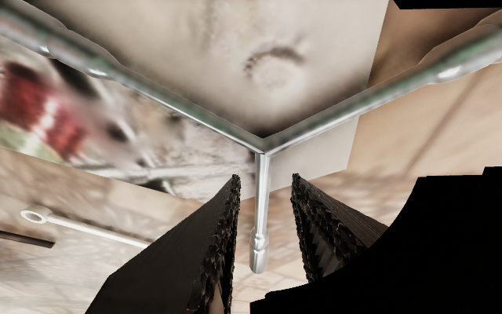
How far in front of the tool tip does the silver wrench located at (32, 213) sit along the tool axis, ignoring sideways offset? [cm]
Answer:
The axial distance from the jaws to the silver wrench located at (32, 213) is 2.0 cm.
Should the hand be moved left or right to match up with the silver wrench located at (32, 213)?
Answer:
Relative to my fingers, the silver wrench located at (32, 213) is on my left.
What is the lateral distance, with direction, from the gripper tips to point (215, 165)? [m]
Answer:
With respect to the gripper tips, the lateral displacement of point (215, 165) is 0.037 m left.
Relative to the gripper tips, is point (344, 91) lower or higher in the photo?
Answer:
In the photo, point (344, 91) appears higher than the gripper tips.
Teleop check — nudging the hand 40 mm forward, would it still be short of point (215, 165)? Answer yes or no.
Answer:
no
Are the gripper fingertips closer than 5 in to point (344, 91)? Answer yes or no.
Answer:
yes
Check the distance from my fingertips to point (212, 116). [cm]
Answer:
The separation between the fingertips and point (212, 116) measures 5.3 cm.
